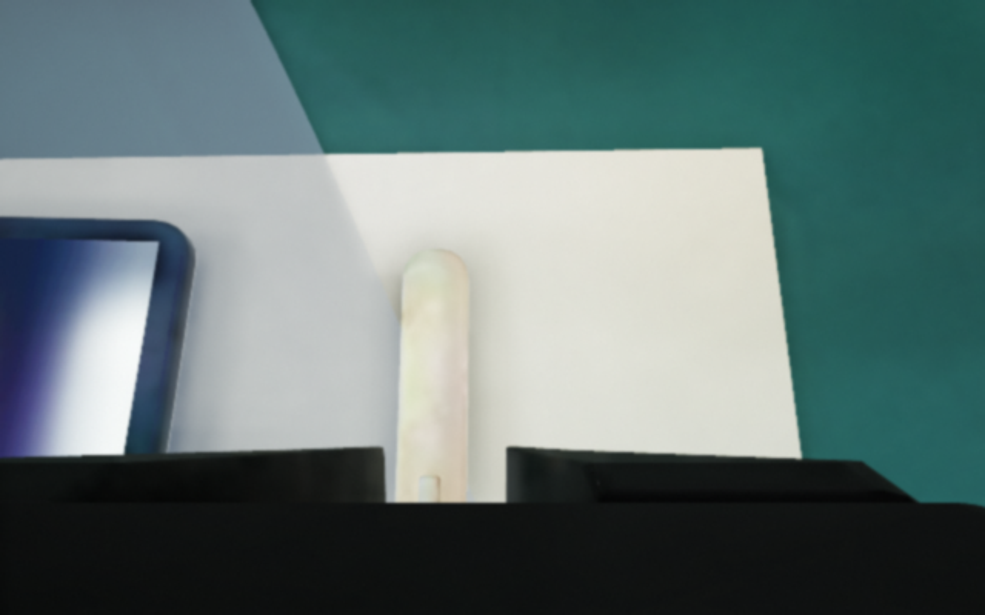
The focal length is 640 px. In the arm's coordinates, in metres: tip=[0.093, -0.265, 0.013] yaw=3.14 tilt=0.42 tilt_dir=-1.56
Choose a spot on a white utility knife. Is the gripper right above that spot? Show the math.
White utility knife: pixel (425, 412)
Where the gripper would land: (458, 480)
Offset right in the picture ≈ -0.008 m
Offset up in the picture ≈ 0.016 m
Picture right, in the arm's axes = (cos(yaw), sin(yaw)) = (cos(3.14), sin(3.14)) = (-1.000, 0.002)
Picture up, in the arm's axes = (-sin(yaw), cos(yaw)) = (-0.002, -1.000)
Move = offset right * picture right + offset up * picture up = -0.008 * (-1.000, 0.002) + 0.016 * (-0.002, -1.000) = (0.008, -0.016) m
Target = tip + move = (0.093, -0.265) + (0.008, -0.016) = (0.101, -0.281) m
Distance to move = sqrt(0.008^2 + (-0.016)^2) = 0.018 m
Lined up (within 0.02 m)? 0.018 < 0.02, so yes
